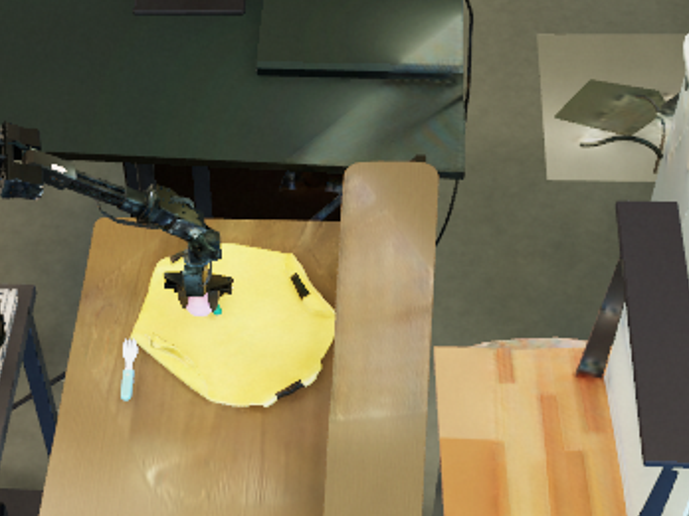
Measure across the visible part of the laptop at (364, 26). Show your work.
Actual size ≈ 36.3 cm
Opposite edges: (261, 25), (462, 28)
Size in pixels = √((462 - 261)² + (28 - 25)²) = 201 px
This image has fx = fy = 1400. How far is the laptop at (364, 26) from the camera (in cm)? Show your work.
Depth = focal length · actual size / size in pixels = 1400 · 36.3 / 201 = 252.8 cm
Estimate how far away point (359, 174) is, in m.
2.080
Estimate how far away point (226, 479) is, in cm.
193.7
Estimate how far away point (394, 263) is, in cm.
197.0
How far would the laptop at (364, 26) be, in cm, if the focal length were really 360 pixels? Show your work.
Depth = focal length · actual size / size in pixels = 360 · 36.3 / 201 = 65.0 cm
